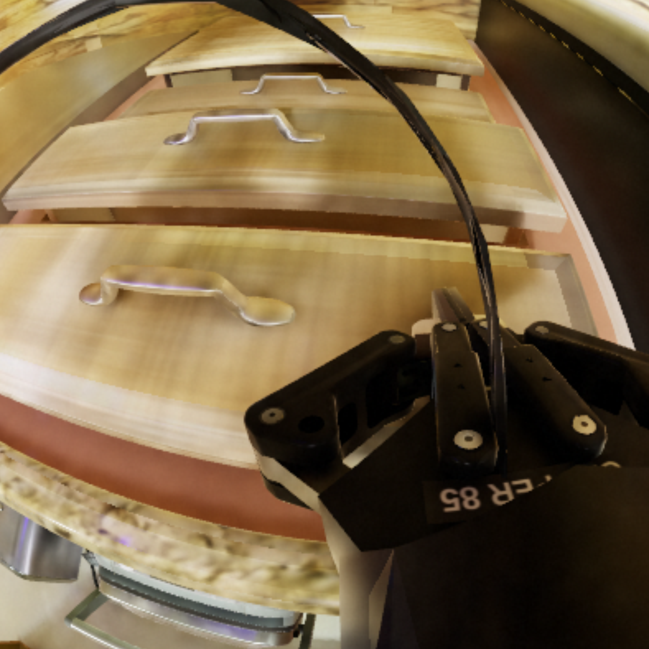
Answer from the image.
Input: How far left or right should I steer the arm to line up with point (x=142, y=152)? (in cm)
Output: left 20.9 centimeters
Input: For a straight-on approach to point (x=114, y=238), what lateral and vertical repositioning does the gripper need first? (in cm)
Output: left 19.3 centimeters; up 2.5 centimeters
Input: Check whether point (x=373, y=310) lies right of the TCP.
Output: no
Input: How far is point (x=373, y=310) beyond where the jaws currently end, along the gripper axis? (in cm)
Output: 0.7 centimeters
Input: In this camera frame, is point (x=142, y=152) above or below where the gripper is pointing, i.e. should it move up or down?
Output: up
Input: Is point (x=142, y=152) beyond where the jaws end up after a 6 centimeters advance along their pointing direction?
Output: yes
